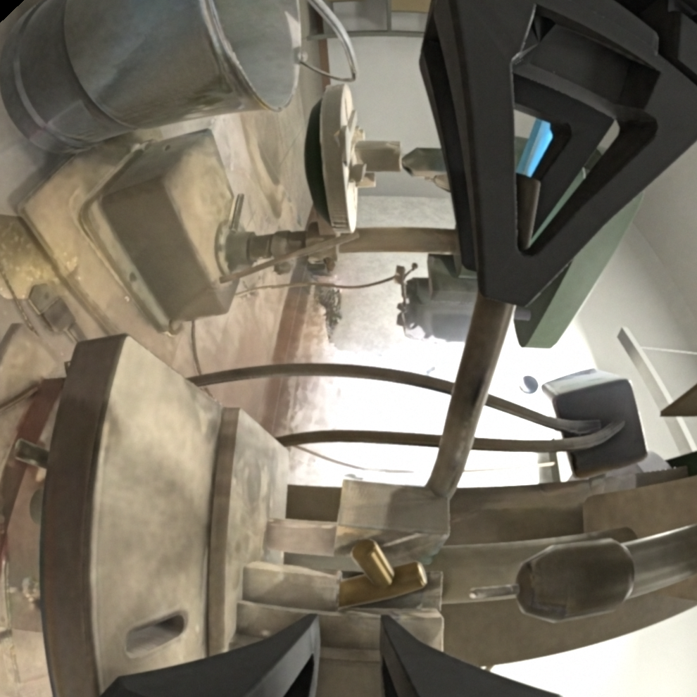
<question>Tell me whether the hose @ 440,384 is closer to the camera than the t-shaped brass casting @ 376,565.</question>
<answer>No</answer>
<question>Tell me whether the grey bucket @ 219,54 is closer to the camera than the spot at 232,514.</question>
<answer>No</answer>
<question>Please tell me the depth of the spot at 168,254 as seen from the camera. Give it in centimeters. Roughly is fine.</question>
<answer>57 centimeters from the camera.</answer>
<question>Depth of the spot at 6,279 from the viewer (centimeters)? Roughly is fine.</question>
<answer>33 centimeters or so.</answer>
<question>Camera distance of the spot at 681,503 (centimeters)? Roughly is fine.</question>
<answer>About 15 centimeters.</answer>
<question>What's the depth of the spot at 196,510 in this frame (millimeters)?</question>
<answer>108 millimeters, roughly.</answer>
